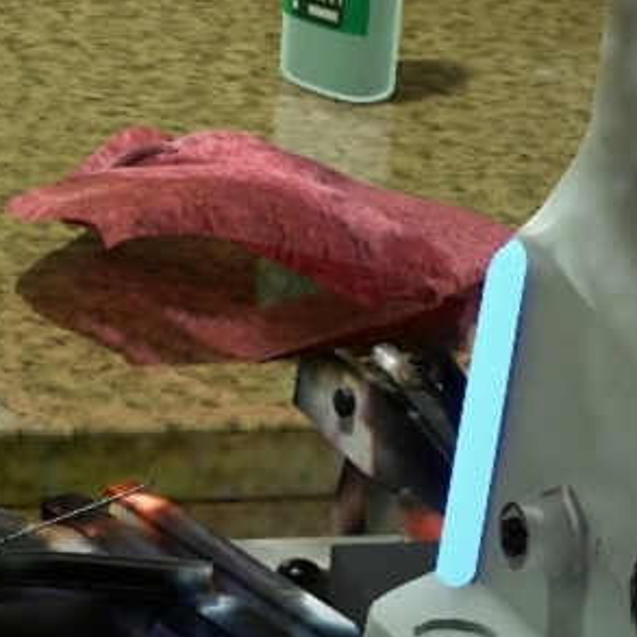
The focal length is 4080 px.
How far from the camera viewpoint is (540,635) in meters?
0.786

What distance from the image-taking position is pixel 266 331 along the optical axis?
105.5 cm

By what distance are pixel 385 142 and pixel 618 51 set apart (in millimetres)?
449

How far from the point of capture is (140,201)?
1.020m

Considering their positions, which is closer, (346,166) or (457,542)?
(457,542)

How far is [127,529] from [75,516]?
0.040ft

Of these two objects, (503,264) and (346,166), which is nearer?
(503,264)

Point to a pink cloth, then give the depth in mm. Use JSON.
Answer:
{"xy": [272, 190], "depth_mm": 1047}

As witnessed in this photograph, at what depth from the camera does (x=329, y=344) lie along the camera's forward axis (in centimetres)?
104.0

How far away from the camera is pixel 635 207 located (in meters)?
0.759

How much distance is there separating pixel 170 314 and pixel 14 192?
0.331ft

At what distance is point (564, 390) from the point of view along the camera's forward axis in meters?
0.770

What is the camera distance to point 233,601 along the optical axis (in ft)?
2.757

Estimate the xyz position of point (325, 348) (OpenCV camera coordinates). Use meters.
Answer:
(0.002, 0.008, 1.041)

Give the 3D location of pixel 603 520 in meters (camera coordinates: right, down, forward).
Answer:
(0.053, 0.038, 0.760)

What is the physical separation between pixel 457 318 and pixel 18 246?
12.8cm

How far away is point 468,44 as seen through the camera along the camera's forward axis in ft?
4.340
